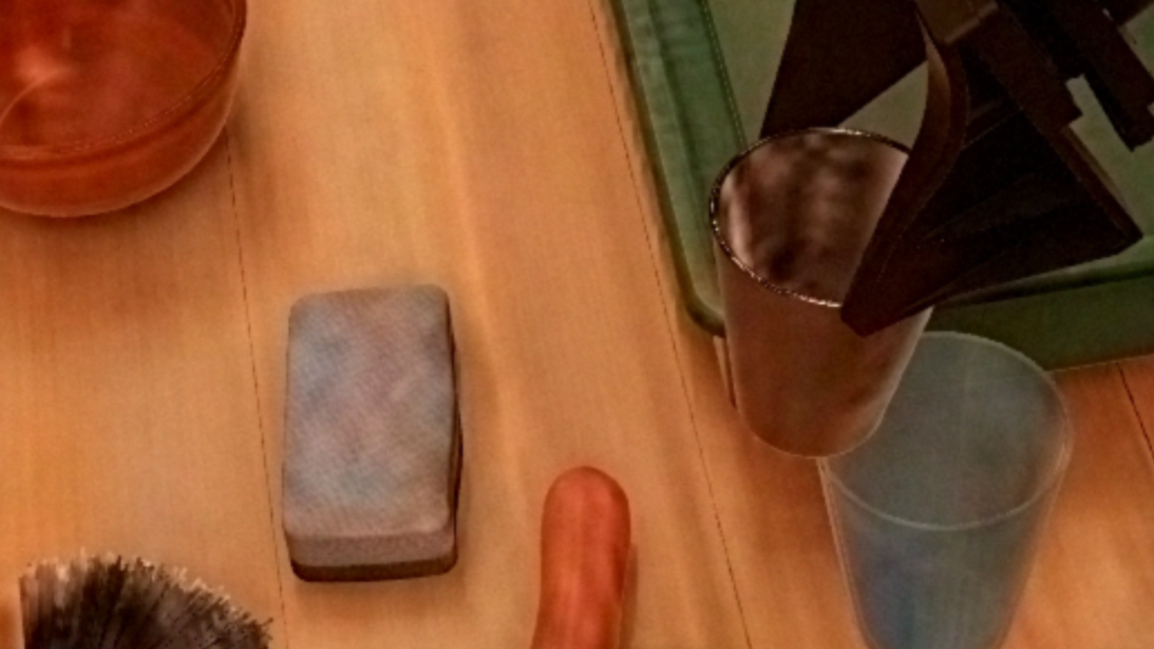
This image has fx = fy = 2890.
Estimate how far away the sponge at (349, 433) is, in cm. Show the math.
Physical span ≈ 6.1 cm
Edges: (284, 433), (462, 433)
Apparent span = 462 - 284 = 178 px
Depth = focal length × physical span / apparent span = 2890 × 6.1 / 178 = 99.0 cm
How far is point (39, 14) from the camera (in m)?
1.143
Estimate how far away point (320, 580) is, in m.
0.972
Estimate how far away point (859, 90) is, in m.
0.799
